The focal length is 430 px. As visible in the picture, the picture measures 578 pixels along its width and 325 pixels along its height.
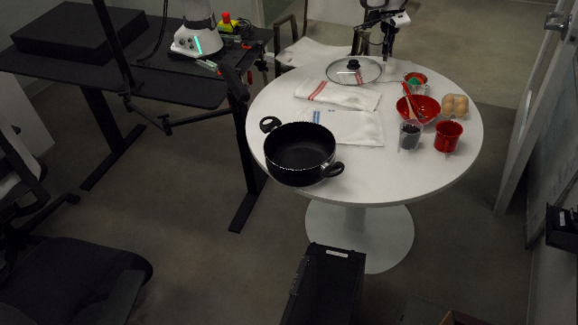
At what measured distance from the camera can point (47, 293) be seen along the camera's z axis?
4.871ft

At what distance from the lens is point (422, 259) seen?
1.986m

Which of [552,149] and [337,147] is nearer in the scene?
[337,147]

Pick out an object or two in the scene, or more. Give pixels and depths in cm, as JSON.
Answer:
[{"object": "red mug", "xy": [447, 138], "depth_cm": 143.7}, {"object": "glass lid", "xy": [339, 72], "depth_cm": 184.5}, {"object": "black pot", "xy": [299, 143], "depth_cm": 155.4}, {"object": "measuring cup", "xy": [407, 143], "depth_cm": 147.6}, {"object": "white towel", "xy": [325, 89], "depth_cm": 180.2}]

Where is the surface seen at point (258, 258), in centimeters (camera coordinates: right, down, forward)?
(-14.6, 46.3, 204.9)

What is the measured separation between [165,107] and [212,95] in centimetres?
151.4

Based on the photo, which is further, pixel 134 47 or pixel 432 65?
pixel 432 65

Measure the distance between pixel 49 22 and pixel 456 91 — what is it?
184.3 centimetres

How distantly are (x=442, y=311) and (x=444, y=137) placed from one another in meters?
0.580

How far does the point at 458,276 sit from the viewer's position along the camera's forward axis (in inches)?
75.20

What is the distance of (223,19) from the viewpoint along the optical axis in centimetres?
188.9

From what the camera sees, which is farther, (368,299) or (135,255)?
(368,299)

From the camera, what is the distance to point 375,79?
1.802 meters

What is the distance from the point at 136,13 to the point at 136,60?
31.0 centimetres

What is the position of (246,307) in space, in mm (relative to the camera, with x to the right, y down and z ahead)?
(-189, 638, 1871)

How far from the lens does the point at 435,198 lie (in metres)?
2.248

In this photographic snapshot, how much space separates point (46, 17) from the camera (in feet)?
6.576

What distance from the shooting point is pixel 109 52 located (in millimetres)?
1841
